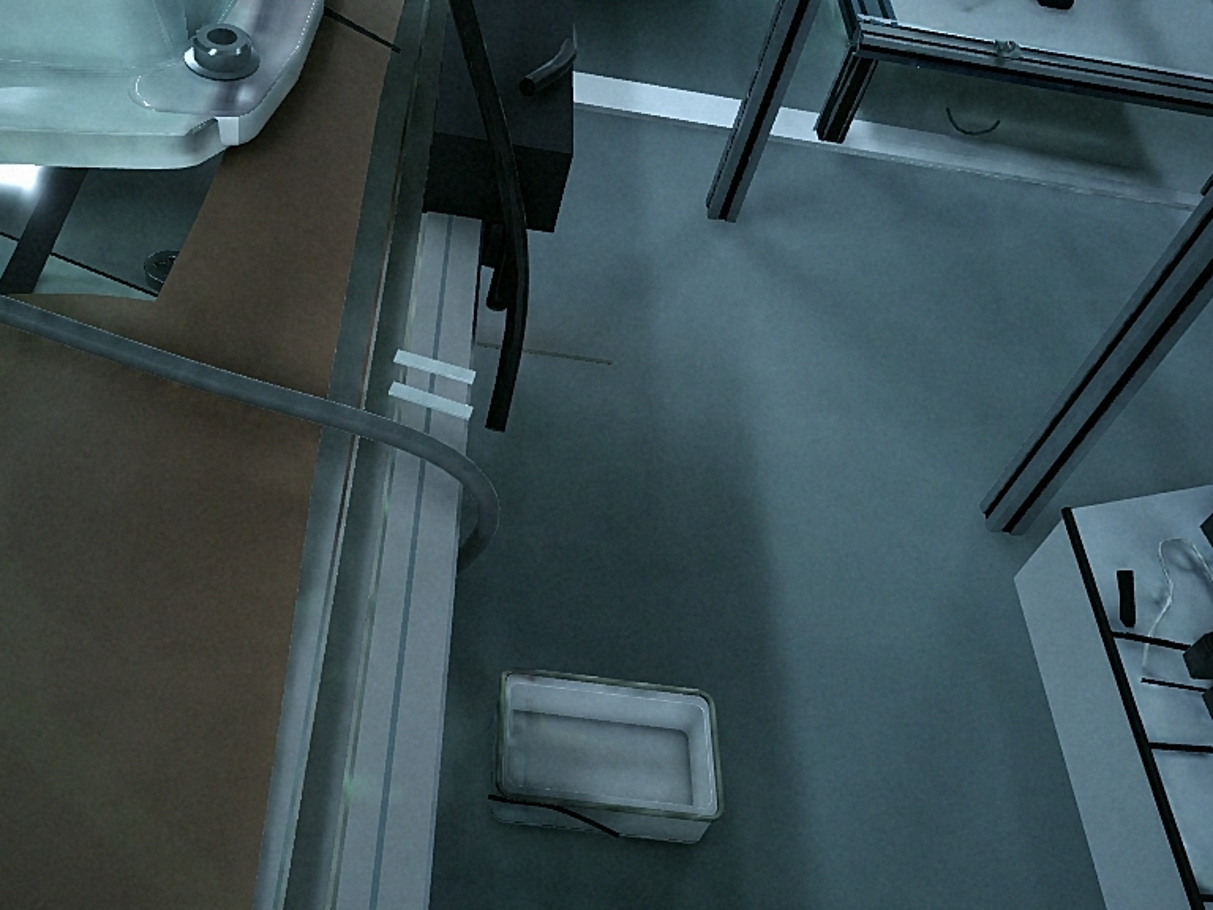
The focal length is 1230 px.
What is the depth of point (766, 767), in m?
1.079
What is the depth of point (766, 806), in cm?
105.3
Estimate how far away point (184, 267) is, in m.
0.255
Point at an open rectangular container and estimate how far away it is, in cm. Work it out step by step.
Pixel: (656, 790)
Opposite edges: (492, 741), (721, 770)
Apparent size = √((721 - 492)² + (770 - 741)²) = 231 px
Physical size ≈ 19.1 cm
Distance from the camera = focal length × physical size / apparent size = 1230 × 19.1 / 231 = 101.7 cm
